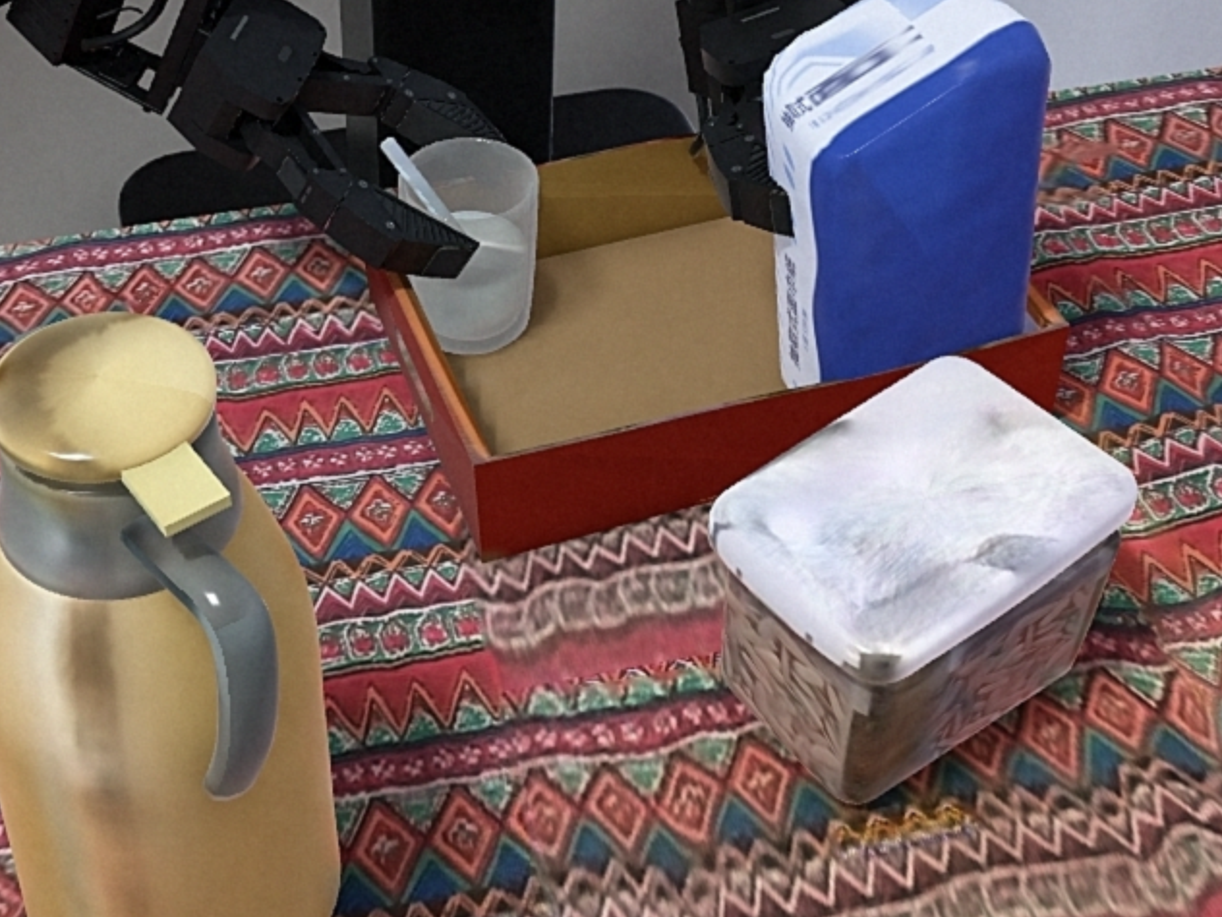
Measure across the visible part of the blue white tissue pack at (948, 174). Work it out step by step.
True size ≈ 12.0 cm
Edge pixels: (781, 186), (1039, 169)
Size in pixels = sqrt((1039 - 781)^2 + (186 - 169)^2) = 259 px
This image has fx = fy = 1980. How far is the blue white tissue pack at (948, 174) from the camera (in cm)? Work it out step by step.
Depth = focal length * true size / size in pixels = 1980 * 12.0 / 259 = 91.7 cm
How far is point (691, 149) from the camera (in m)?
1.134
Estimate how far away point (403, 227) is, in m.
1.019
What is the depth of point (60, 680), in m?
0.687
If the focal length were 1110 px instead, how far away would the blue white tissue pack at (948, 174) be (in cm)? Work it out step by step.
Depth = focal length * true size / size in pixels = 1110 * 12.0 / 259 = 51.4 cm
